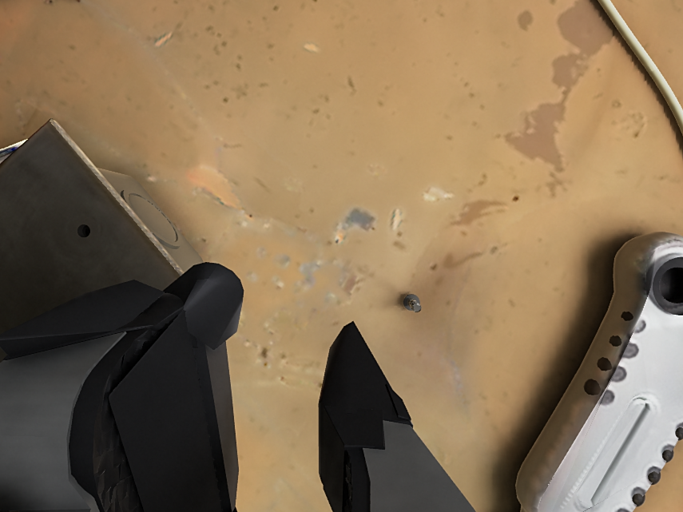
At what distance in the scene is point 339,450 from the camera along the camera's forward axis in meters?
0.07

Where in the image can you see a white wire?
(603, 1)

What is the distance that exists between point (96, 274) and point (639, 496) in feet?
0.67

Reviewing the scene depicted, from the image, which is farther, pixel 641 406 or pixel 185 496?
pixel 641 406

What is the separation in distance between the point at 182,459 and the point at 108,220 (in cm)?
8.7

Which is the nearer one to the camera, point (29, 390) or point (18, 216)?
point (29, 390)

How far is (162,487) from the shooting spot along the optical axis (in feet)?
0.21

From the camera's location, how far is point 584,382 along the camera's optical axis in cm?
16.7

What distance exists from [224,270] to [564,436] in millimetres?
155

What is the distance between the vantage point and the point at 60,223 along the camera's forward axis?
5.02 inches

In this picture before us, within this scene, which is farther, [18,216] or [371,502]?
[18,216]

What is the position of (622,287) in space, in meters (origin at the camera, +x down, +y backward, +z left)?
(0.012, -0.166, -0.106)

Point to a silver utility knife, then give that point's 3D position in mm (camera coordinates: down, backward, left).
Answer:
(617,434), at (65, -162, -101)

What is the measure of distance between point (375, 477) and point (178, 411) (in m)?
0.03

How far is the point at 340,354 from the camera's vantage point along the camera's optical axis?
0.273 feet

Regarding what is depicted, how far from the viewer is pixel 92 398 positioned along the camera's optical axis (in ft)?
0.16

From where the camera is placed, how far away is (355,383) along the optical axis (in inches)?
3.00

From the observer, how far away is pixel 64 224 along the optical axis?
128mm

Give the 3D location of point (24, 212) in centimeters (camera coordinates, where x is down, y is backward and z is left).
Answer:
(-1.3, -12.7, 9.6)
